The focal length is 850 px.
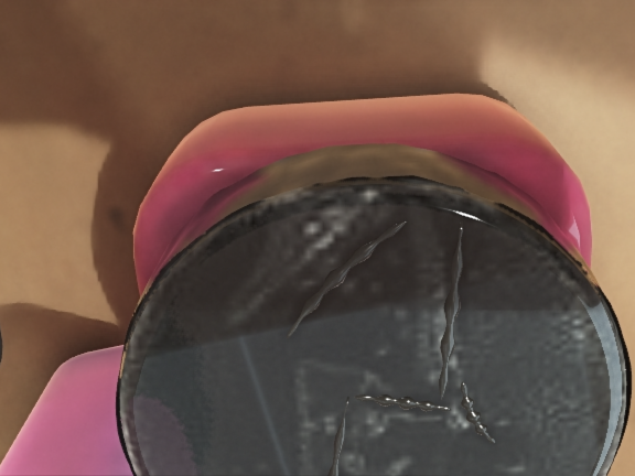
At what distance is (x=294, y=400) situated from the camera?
0.488 ft

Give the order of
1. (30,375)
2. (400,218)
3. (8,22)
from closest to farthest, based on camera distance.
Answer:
(400,218) → (8,22) → (30,375)

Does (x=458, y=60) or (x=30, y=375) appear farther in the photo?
(x=30, y=375)

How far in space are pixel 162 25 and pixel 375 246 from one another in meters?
0.08

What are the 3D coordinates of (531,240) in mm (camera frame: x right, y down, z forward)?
(35, 0, 136)

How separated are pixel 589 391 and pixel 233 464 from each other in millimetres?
65

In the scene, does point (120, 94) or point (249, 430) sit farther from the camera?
point (120, 94)

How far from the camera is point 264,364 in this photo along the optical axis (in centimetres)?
14.6

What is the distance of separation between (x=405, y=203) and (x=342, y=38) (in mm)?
66

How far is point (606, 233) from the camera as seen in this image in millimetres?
204

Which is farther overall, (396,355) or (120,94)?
(120,94)

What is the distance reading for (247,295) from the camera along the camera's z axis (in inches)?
5.54

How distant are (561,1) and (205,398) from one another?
113 mm

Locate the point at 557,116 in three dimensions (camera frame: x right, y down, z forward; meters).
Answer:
(0.055, -0.028, 0.193)

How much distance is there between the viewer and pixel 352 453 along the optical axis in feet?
0.50

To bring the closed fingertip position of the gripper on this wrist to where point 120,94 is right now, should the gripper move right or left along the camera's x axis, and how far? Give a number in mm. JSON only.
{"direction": "left", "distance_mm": 51}

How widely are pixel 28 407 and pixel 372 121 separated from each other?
4.97 inches

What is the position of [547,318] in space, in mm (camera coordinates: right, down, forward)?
(39, 14, 142)

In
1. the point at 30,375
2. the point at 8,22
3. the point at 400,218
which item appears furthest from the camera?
the point at 30,375

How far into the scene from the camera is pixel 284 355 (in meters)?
0.14

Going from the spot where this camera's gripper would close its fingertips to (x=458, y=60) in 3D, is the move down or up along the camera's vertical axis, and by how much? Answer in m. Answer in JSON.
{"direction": "up", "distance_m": 0.047}

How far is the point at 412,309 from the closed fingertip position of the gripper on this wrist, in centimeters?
4.2

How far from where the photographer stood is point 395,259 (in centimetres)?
13.8

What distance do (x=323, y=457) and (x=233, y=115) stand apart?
0.07 metres

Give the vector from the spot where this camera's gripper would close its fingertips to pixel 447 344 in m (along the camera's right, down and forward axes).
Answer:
(0.016, 0.011, 0.043)

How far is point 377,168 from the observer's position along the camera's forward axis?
0.14 m

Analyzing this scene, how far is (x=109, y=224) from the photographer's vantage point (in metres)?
0.21
